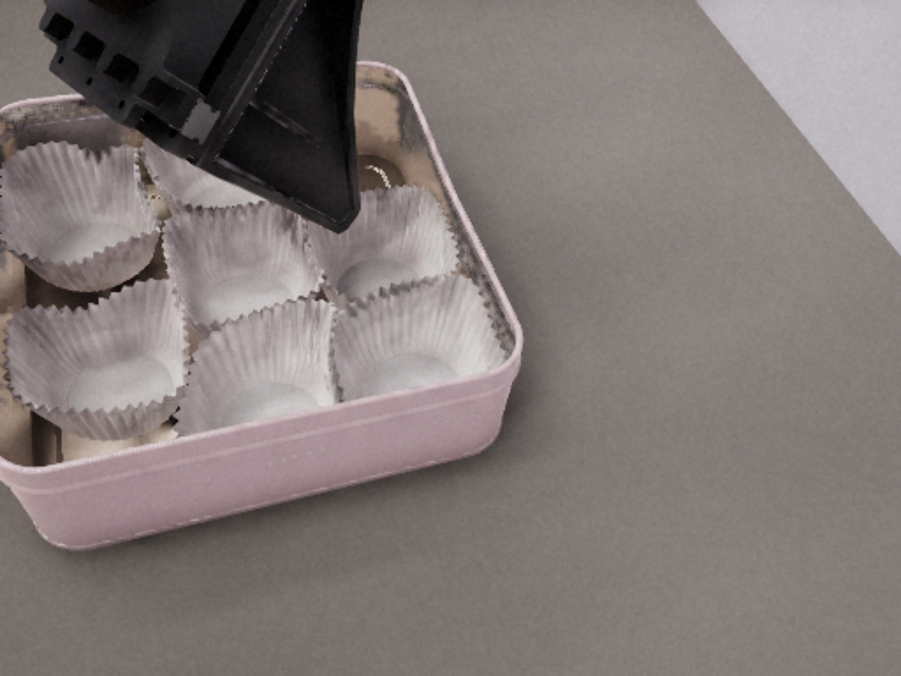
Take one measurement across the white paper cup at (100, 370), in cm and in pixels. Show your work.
Real span ≈ 5.1 cm
Opposite edges: (86, 310), (116, 439)
Apparent span = sqrt((116 - 86)^2 + (439 - 310)^2) = 132 px
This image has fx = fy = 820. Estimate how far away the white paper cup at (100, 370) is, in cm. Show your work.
Distance from the camera = focal length * real span / apparent span = 820 * 5.1 / 132 = 31.7 cm
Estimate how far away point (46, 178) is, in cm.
36.1
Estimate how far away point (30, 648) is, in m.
0.27
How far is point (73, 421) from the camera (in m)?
0.29
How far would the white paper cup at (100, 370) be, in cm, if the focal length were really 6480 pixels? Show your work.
Distance from the camera = focal length * real span / apparent span = 6480 * 5.1 / 132 = 250.4 cm
